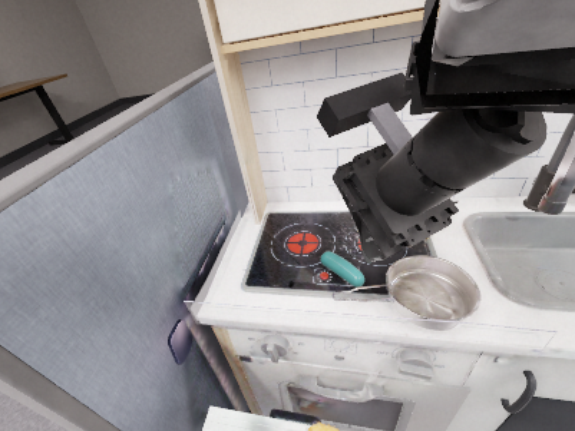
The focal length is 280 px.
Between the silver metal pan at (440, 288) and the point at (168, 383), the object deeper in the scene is the point at (168, 383).
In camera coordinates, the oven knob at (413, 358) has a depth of 13.9 inches.
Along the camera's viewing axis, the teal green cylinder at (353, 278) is 15.0 inches out.
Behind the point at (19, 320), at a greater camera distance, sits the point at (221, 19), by 4.8 inches.
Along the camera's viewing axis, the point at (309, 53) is 16.6 inches out.
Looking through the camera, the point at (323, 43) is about 16.2 inches away.
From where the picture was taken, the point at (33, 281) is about 9.6 inches away.
